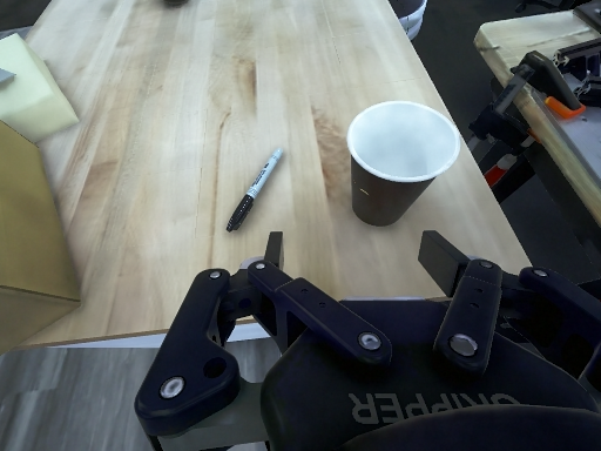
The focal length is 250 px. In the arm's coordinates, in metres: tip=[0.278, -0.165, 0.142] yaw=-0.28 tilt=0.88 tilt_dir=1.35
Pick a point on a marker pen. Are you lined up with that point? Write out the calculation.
Marker pen: at (254, 187)
Where the gripper would land if it went straight down: (339, 277)
Gap right in the picture ≈ -0.099 m
Gap up in the picture ≈ 0.114 m
Picture right, in the arm's axes = (cos(yaw), sin(yaw)) = (cos(-0.28), sin(-0.28)) = (0.961, -0.276)
Picture up, in the arm's axes = (-sin(yaw), cos(yaw)) = (0.276, 0.961)
Move = gap right × picture right + gap up × picture up = -0.099 × (0.961, -0.276) + 0.114 × (0.276, 0.961) = (-0.064, 0.137) m
Goal = tip + move = (0.278, -0.165) + (-0.064, 0.137) = (0.214, -0.028) m
Distance to move = √((-0.064)² + 0.137²) = 0.151 m
Lined up (within 0.02 m)? 0.151 ≥ 0.02, so no
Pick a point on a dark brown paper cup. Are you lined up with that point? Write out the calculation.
Dark brown paper cup: at (411, 145)
Where the gripper would land if it went straight down: (339, 277)
Gap right in the picture ≈ 0.076 m
Gap up in the picture ≈ 0.115 m
Picture right, in the arm's axes = (cos(yaw), sin(yaw)) = (cos(-0.28), sin(-0.28)) = (0.961, -0.276)
Picture up, in the arm's axes = (-sin(yaw), cos(yaw)) = (0.276, 0.961)
Move = gap right × picture right + gap up × picture up = 0.076 × (0.961, -0.276) + 0.115 × (0.276, 0.961) = (0.105, 0.090) m
Goal = tip + move = (0.278, -0.165) + (0.105, 0.090) = (0.383, -0.075) m
Distance to move = √(0.105² + 0.090²) = 0.138 m
Lined up (within 0.02 m)? 0.138 ≥ 0.02, so no
